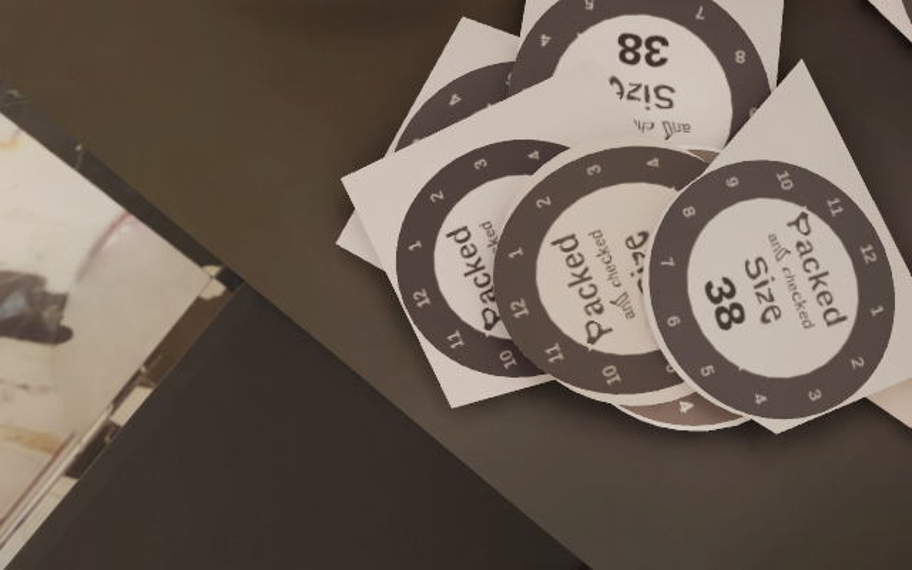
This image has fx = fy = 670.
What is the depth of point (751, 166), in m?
0.127
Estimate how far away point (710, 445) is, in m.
0.126
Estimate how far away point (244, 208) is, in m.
0.135
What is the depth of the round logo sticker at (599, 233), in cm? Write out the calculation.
True span: about 4.9 cm
Endpoints: (589, 397), (606, 138)
Span in the image = sqrt((606 - 589)^2 + (397 - 138)^2) = 260 px
Distance from the camera = focal length * true span / span in the image = 670 * 4.9 / 260 = 12.6 cm
